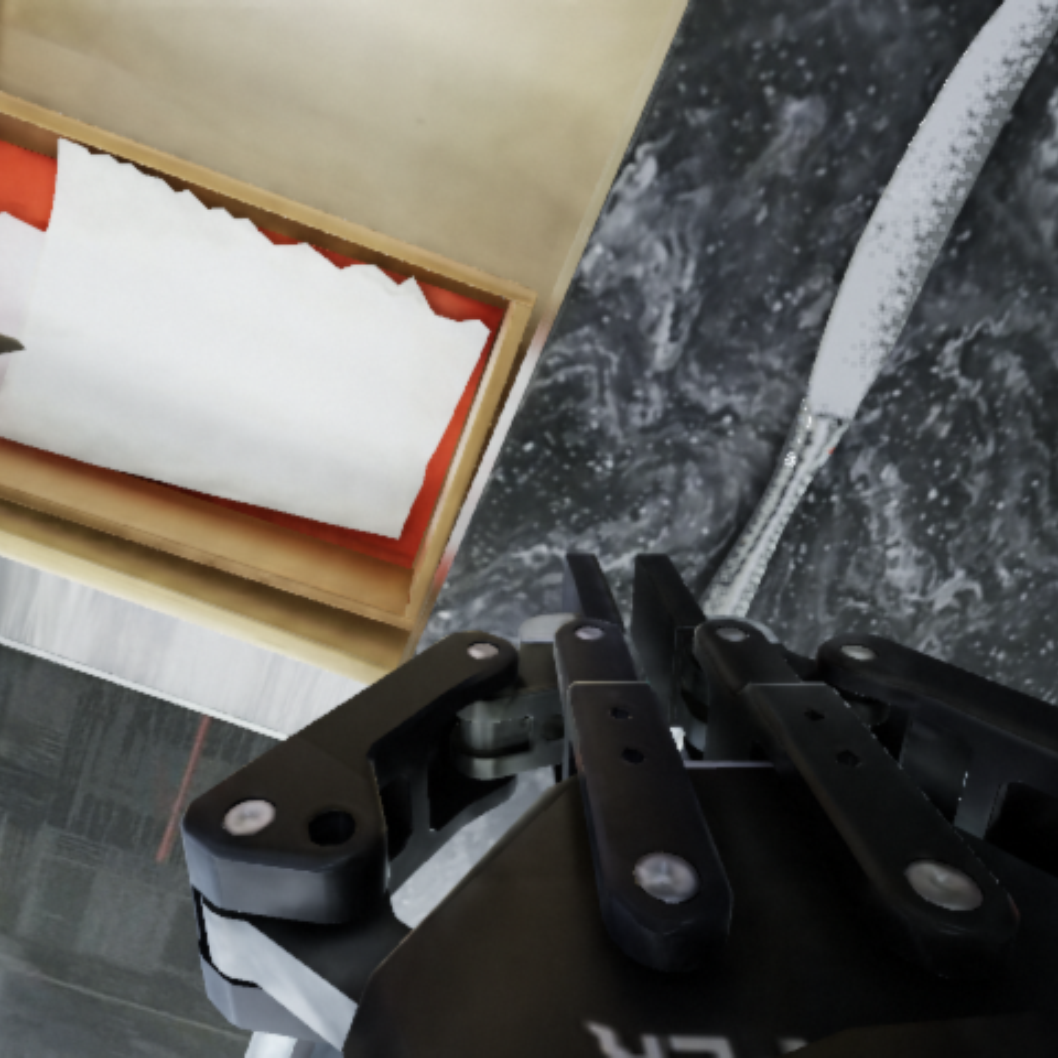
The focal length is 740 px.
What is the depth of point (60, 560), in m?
0.31
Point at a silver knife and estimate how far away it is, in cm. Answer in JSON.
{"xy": [933, 206], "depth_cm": 18.3}
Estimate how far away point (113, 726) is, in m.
1.27
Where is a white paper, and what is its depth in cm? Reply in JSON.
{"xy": [186, 353], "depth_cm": 33.9}
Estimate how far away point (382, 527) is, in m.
0.36
